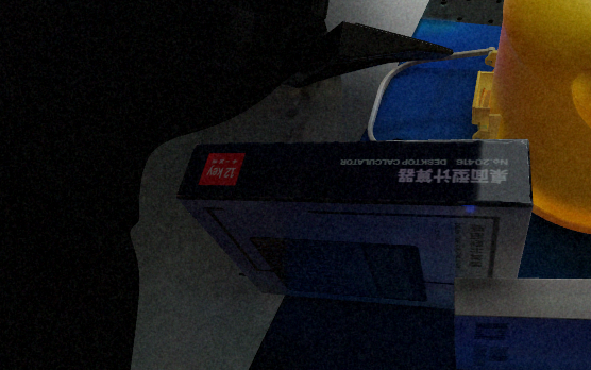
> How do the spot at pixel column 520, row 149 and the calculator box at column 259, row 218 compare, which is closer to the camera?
spot at pixel column 520, row 149
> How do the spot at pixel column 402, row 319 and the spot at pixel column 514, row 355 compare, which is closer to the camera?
spot at pixel column 514, row 355
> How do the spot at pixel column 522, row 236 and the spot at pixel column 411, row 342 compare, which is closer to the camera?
spot at pixel column 522, row 236
